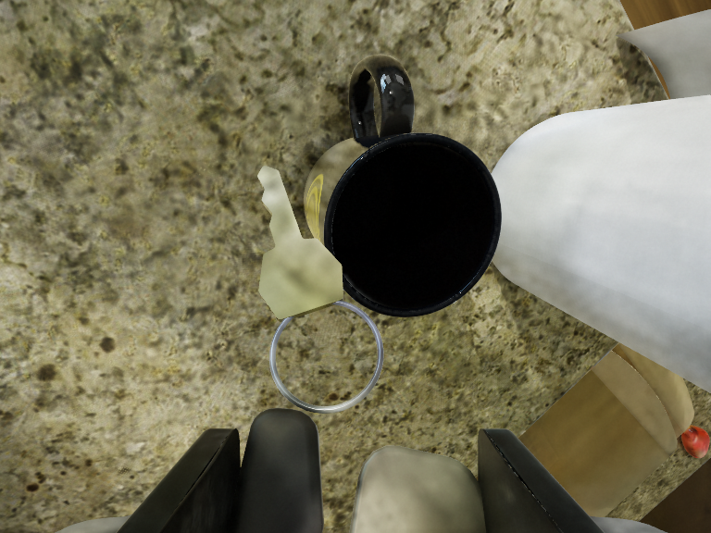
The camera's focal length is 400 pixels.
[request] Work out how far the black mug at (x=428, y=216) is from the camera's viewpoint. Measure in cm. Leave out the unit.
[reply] 25.8
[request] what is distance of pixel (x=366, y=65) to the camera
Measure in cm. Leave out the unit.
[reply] 18.2
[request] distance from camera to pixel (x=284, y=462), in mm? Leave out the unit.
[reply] 83
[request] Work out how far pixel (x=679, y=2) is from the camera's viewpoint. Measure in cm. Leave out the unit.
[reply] 129.3
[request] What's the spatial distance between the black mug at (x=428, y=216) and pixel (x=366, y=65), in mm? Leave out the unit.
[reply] 105
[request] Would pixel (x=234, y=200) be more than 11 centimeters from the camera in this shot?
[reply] yes
